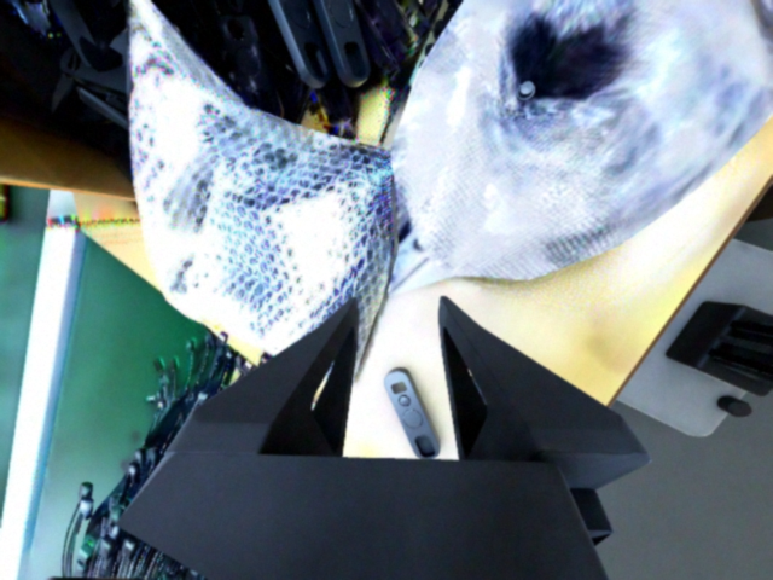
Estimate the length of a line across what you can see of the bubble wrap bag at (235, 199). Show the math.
True size ≈ 20.4 cm
Edges: (170, 304), (285, 121)
Size in the image = √((285 − 170)² + (304 − 121)²) = 216 px
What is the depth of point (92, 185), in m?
0.207
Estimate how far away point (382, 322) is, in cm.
24.3
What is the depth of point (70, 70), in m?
0.192
